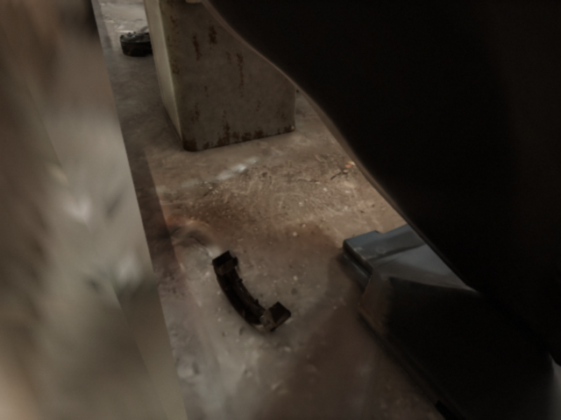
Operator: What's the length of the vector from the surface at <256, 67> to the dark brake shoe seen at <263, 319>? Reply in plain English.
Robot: It's about 18.2in.
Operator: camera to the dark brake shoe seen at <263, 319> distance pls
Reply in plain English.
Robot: Maybe 16.1in.
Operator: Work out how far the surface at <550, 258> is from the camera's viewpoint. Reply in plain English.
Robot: About 12.4in.
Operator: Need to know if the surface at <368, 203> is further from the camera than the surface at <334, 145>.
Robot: No.
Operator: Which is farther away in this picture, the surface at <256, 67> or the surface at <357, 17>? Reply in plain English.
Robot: That's the surface at <256, 67>.
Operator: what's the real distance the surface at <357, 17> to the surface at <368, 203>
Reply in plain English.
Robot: approx 16.7in
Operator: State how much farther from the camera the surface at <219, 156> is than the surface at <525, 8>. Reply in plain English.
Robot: The surface at <219, 156> is 22.4in farther back.
